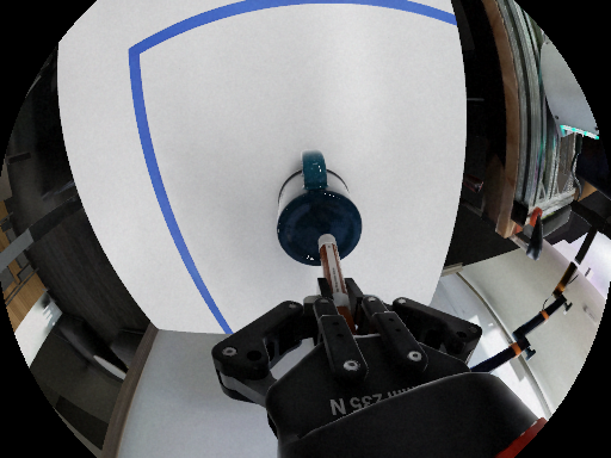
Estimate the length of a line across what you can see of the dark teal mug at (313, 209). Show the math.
Real span: about 8.9 cm
Opposite edges: (277, 227), (348, 192)
Apparent span = sqrt((348 - 277)^2 + (227 - 192)^2) = 79 px
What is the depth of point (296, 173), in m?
0.281
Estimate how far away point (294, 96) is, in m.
0.237
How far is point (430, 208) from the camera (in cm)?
32.2
